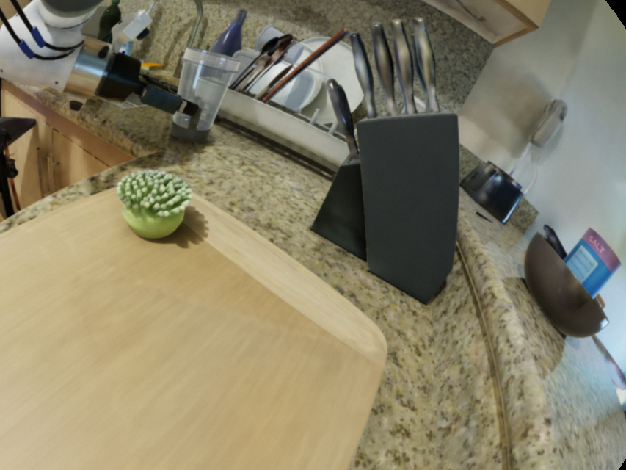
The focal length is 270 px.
Prompt: distance from camera to the clear container seen at <208, 89>?
Response: around 0.369 m

Prompt: From where this photo was taken, how far away is the black knife block seen at <412, 172>?
Response: around 0.281 m

Prompt: Tell me which of pixel <520, 420> and the faucet spout seen at <194, 29> is more distant from the lens.
Response: the faucet spout seen at <194, 29>

